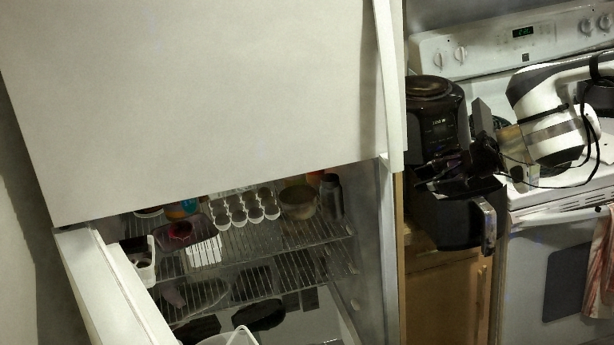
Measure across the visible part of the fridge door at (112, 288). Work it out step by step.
True span ~ 15.3 cm
Endpoints: (79, 308), (140, 272)
Apparent span = sqrt((140 - 79)**2 + (308 - 272)**2) = 71 px
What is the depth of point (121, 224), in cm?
205.4
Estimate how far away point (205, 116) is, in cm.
130.8
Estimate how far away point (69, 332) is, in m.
1.602
